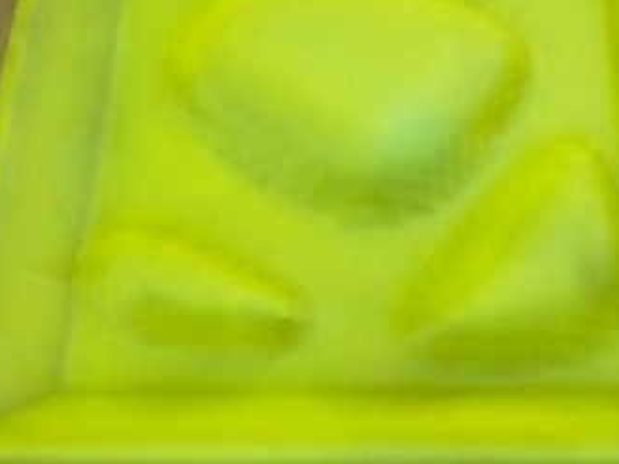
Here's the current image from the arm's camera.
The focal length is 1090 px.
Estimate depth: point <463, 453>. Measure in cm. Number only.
6.5
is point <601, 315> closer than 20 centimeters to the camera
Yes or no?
Yes.
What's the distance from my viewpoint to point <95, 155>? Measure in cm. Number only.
8.1
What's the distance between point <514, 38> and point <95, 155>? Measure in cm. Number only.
3.3
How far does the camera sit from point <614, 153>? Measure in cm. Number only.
8.0
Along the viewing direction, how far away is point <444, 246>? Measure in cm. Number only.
7.7
